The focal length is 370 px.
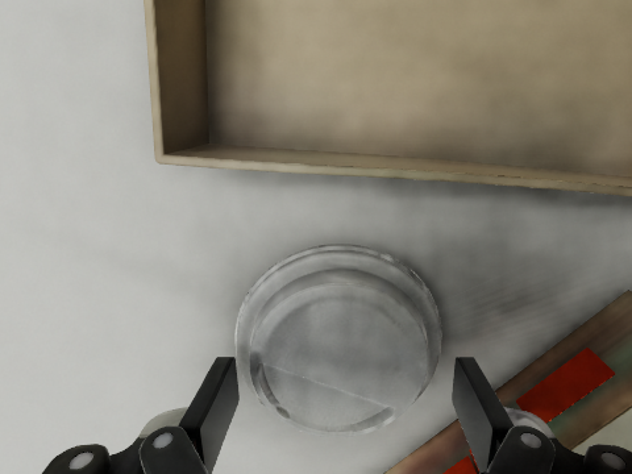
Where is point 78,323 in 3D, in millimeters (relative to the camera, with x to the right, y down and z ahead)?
(-105, 38, 171)

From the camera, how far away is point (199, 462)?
94mm

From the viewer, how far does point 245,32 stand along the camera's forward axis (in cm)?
12.9

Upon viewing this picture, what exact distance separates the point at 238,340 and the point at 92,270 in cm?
6.9

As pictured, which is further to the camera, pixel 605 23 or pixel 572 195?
pixel 572 195

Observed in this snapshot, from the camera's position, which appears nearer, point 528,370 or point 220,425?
point 220,425

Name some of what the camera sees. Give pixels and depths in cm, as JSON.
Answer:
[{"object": "round lid", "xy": [339, 350], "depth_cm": 14.7}]

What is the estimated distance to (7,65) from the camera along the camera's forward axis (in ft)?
0.460

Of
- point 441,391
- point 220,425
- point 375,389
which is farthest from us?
point 441,391

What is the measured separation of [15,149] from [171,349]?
0.101 metres

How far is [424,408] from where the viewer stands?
177 mm

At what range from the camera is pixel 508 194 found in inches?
5.65

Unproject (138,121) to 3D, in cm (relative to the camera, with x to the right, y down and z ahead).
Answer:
(-6.6, -4.3, 14.3)

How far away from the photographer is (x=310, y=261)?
0.485 ft

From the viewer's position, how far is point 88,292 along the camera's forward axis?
0.546ft

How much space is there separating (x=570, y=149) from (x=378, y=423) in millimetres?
136

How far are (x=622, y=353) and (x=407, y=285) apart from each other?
8.8 centimetres

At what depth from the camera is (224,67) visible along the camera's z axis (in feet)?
0.435
